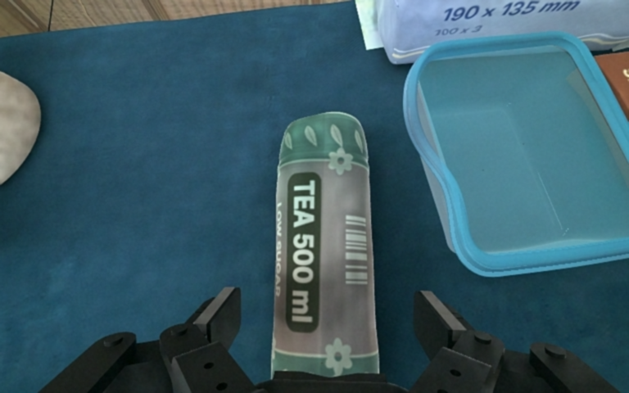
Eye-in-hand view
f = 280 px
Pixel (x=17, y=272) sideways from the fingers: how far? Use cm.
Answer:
From here, 22.3 cm left.
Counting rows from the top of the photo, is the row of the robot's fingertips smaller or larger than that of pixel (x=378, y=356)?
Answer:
The row number is smaller for the robot's fingertips.
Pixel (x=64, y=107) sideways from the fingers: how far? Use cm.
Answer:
From here, 22.8 cm left.
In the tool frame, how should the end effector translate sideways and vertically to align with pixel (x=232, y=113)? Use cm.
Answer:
Move the gripper 7.9 cm left and 11.7 cm up.
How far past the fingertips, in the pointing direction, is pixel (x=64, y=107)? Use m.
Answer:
Around 0.104 m forward.
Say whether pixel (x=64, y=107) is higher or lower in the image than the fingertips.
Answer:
In the image, pixel (x=64, y=107) appears higher than the fingertips.
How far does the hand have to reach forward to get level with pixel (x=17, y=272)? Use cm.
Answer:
Still 5.2 cm.
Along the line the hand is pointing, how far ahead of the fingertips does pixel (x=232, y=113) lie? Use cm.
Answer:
Approximately 10.1 cm.
